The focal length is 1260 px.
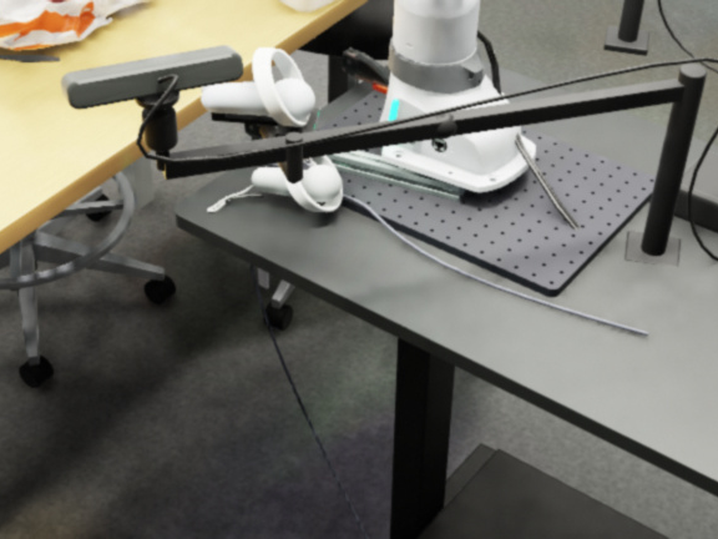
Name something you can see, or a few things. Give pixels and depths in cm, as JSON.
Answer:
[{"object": "controller", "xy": [264, 96], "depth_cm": 134.7}, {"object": "chair", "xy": [67, 253], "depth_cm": 280.5}]

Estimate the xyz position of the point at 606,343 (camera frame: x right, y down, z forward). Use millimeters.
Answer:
(292, 88, 1483)

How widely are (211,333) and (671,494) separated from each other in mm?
1047

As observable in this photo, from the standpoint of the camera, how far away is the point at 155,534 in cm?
239.0

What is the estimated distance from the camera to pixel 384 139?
135.9 centimetres

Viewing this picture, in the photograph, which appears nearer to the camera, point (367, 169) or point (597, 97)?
point (597, 97)

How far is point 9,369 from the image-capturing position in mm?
2713

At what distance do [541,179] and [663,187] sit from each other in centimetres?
18.0

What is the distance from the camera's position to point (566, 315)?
1524mm

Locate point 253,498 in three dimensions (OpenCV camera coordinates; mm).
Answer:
(-205, 446, 2462)

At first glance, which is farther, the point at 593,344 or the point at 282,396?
the point at 282,396

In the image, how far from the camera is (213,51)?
1248 millimetres

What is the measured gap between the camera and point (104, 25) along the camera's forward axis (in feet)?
6.042

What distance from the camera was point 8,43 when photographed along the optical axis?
175.4cm

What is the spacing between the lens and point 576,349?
1.474 meters

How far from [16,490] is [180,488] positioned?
31.4 centimetres

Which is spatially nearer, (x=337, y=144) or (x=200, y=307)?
(x=337, y=144)

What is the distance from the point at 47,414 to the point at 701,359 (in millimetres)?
1566
